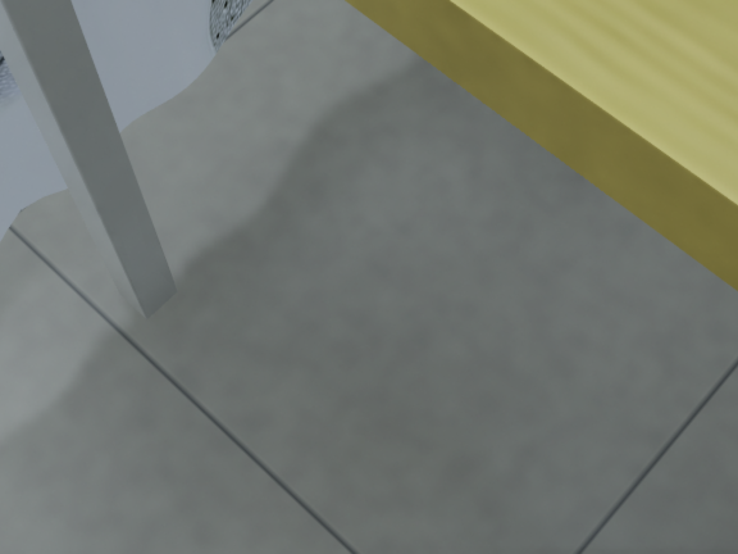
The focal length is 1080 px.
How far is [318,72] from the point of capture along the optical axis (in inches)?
43.77

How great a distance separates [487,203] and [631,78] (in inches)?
32.95

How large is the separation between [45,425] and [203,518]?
167 mm

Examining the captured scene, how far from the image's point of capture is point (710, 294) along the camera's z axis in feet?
3.307

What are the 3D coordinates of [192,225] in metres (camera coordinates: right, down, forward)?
(-0.170, -0.050, 1.035)

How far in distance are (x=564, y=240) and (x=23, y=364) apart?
51.7 cm

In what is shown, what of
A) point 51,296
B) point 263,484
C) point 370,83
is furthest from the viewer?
point 370,83

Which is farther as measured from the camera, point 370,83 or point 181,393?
point 370,83

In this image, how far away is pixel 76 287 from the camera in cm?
100.5

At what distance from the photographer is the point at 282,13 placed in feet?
3.753

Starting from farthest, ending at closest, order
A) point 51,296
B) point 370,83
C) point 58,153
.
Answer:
point 370,83
point 51,296
point 58,153

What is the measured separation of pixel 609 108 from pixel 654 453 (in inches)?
30.78

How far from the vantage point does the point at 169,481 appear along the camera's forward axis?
928 millimetres

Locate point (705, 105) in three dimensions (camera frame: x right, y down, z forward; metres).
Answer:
(0.065, -0.033, 0.211)

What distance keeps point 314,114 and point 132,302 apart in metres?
0.271

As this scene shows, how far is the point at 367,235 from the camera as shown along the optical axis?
1031 mm

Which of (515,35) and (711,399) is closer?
(515,35)

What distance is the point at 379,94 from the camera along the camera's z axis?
43.34 inches

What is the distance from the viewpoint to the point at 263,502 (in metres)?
0.921

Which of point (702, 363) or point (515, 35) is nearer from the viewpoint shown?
point (515, 35)

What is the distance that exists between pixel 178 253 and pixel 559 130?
0.826m

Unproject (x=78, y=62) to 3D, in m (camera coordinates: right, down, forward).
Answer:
(-0.182, -0.135, 0.671)

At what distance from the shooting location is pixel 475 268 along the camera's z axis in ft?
3.338
